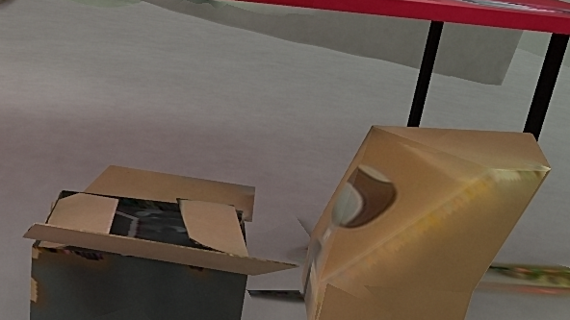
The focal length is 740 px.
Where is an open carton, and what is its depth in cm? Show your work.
Pixel: (155, 287)
Edges: (31, 247), (271, 272)
Size in the image = sqrt((271 - 31)^2 + (272 - 247)^2) = 241 px
True size: about 49.0 cm
Distance = focal length * true size / size in the image = 740 * 49.0 / 241 = 150.5 cm
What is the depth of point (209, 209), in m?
1.74
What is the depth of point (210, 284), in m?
1.55
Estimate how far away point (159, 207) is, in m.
1.82
